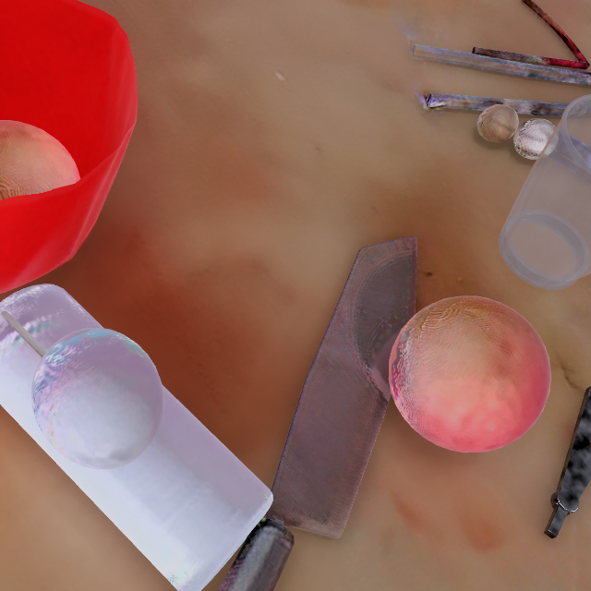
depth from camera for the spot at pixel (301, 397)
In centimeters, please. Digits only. 31
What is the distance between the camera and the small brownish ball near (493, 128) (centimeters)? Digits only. 43
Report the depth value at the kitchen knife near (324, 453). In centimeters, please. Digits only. 30
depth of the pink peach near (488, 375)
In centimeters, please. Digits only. 27
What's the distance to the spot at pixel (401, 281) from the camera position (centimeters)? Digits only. 36
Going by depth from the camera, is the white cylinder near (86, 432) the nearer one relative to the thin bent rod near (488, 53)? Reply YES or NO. YES
